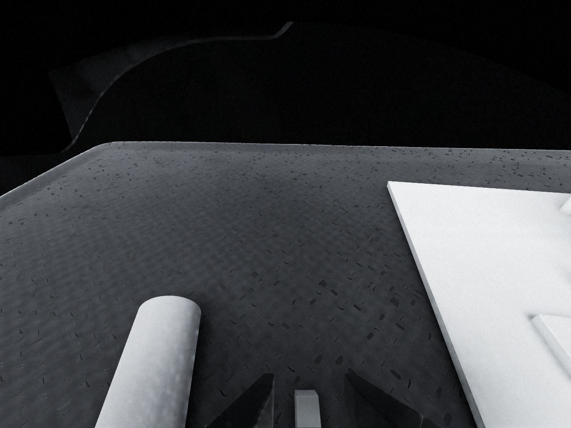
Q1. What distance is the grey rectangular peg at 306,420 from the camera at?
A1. 88 mm

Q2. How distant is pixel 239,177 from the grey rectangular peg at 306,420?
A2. 245 mm

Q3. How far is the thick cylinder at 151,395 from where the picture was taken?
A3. 91 mm

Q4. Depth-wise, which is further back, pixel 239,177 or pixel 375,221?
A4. Pixel 239,177

